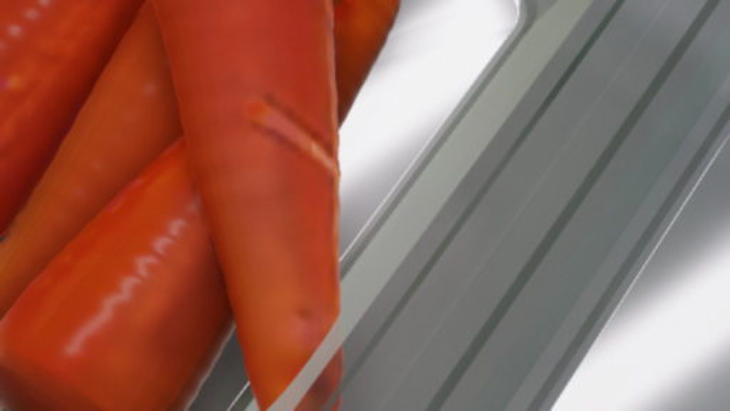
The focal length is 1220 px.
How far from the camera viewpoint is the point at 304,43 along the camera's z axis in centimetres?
25.4

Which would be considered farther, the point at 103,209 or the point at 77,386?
the point at 103,209

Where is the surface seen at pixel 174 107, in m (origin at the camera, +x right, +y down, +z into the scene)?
(-0.043, -0.022, 0.277)

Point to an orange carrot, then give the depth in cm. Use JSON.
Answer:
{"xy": [270, 173], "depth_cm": 24.8}

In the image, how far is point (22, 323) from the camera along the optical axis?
250mm

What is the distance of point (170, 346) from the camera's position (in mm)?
253

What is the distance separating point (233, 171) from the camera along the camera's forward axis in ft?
0.817

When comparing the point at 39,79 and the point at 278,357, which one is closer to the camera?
the point at 278,357

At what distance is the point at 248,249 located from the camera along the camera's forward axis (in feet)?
0.819

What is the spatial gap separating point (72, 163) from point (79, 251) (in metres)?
0.027

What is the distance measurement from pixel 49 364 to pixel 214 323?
36 mm

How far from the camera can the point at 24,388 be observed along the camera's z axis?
24.5 centimetres

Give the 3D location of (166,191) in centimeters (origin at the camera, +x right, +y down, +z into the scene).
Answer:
(-4.3, -0.3, 26.4)

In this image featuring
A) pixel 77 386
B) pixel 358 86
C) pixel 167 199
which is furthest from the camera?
pixel 358 86

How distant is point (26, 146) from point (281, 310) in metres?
0.072

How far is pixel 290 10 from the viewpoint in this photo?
25.2cm

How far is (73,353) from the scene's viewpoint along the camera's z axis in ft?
0.801
